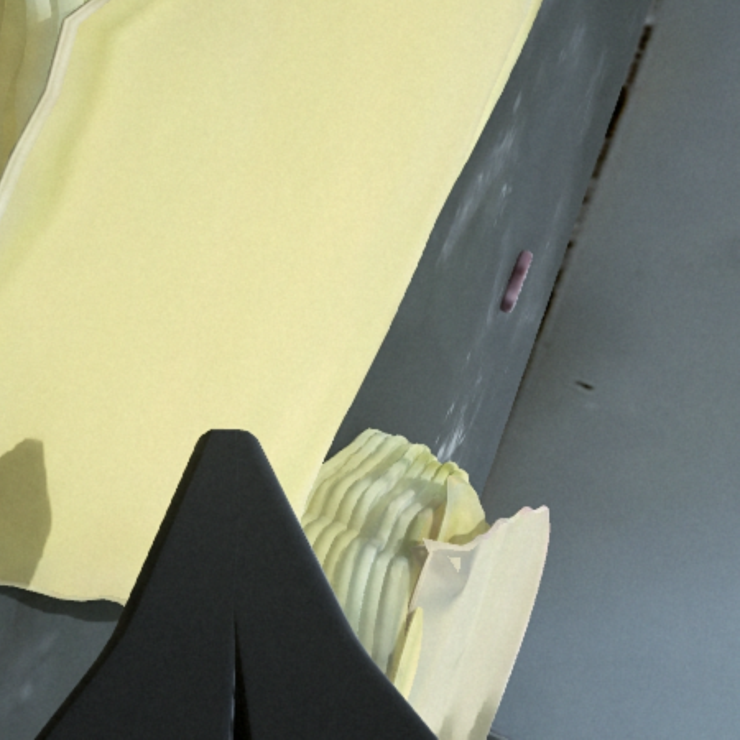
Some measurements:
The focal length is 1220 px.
Left or right of the claw is the ham scrap?

right

fingertips to the point at (466, 155) under 30cm? Answer yes or no.

yes

Teleop check — nudging the hand 60cm forward, would it still be short of the ham scrap? Answer yes or no.

no

My fingers vs the point at (382, 58): how far apart, left to right?

2.2cm to the right

Along the tool's pointing axis, how far past the tip is the point at (382, 58)?

7.8cm

